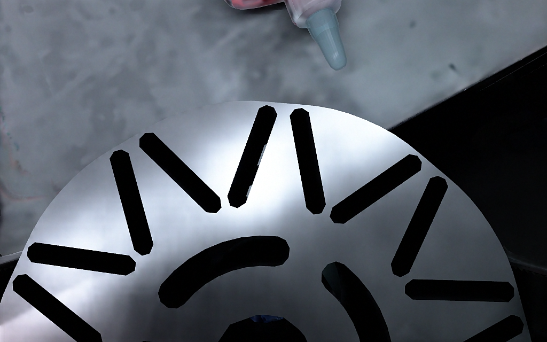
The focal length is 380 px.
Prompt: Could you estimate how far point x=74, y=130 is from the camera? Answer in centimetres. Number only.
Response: 22.9

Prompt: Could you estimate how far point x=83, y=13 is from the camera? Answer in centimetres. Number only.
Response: 23.4

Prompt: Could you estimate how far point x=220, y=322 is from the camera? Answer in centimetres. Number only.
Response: 5.3

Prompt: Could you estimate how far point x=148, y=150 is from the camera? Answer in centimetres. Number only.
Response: 5.7

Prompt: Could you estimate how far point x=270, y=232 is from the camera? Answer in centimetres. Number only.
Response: 5.3

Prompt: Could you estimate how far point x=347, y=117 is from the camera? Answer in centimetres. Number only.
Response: 5.4

